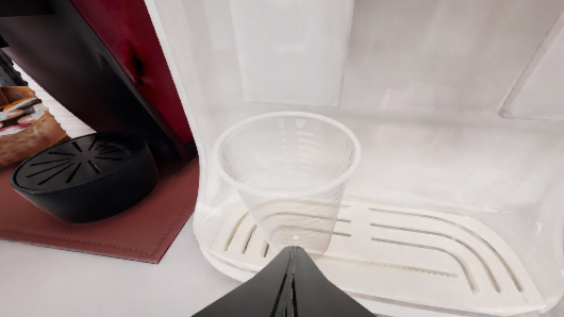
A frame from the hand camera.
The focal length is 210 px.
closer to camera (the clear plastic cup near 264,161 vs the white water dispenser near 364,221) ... The clear plastic cup
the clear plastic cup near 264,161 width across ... 6 centimetres
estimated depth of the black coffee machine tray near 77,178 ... 18 centimetres
